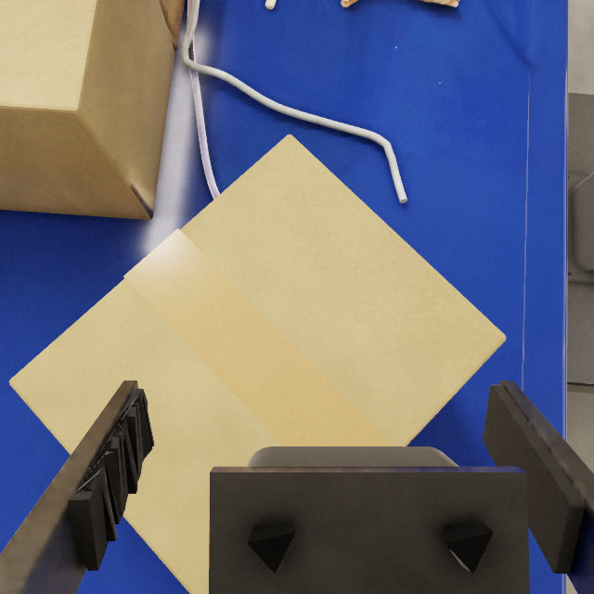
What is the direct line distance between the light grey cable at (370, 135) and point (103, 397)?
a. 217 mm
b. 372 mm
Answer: b
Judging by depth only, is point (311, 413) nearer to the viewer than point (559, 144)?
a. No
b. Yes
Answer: b
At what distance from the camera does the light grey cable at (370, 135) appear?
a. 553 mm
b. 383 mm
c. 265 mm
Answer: a
